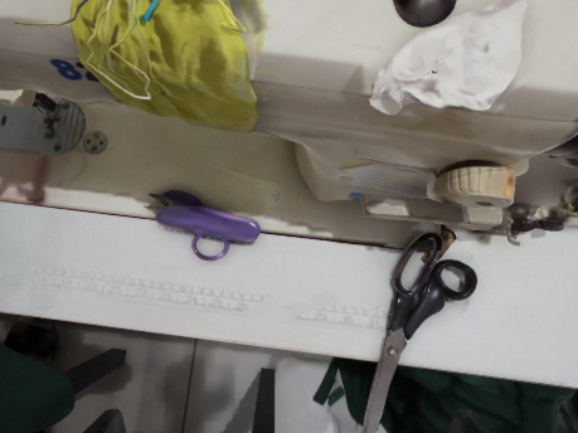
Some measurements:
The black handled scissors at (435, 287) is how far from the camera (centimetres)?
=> 34.6 cm
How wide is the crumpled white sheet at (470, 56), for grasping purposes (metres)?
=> 0.038 m
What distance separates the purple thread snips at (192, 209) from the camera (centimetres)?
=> 35.8 cm
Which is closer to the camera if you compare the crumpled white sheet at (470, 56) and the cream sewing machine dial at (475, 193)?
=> The crumpled white sheet
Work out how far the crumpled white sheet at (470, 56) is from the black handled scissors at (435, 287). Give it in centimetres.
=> 24.9 cm
